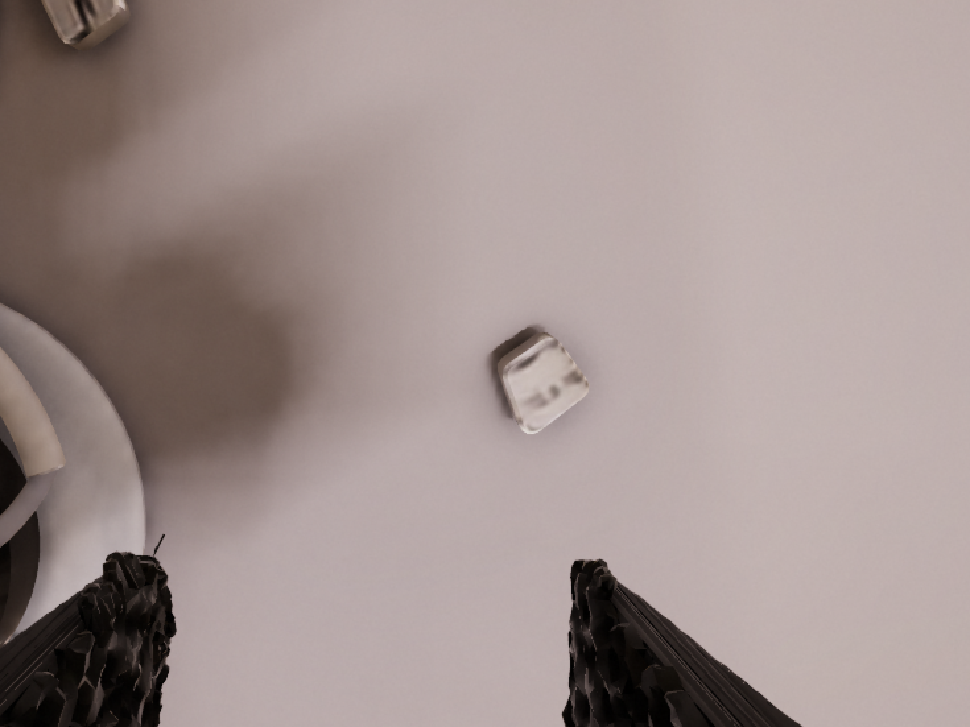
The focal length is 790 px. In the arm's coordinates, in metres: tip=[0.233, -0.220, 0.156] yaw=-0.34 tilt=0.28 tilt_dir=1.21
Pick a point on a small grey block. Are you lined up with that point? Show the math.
Small grey block: at (537, 368)
Going straight down, the gripper lands at: (370, 397)
Error right in the image ≈ 0.039 m
Error up in the image ≈ 0.010 m
Image right, in the arm's axes = (cos(yaw), sin(yaw)) = (cos(-0.34), sin(-0.34)) = (0.943, -0.333)
Image up, in the arm's axes = (-sin(yaw), cos(yaw)) = (0.333, 0.943)
Move = error right * image right + error up * image up = 0.039 * (0.943, -0.333) + 0.010 * (0.333, 0.943) = (0.040, -0.004) m
Target = tip + move = (0.233, -0.220) + (0.040, -0.004) = (0.273, -0.224) m
Distance to move = sqrt(0.040^2 + (-0.004)^2) = 0.040 m
Lined up (within 0.02 m)? 0.040 >= 0.02, so no
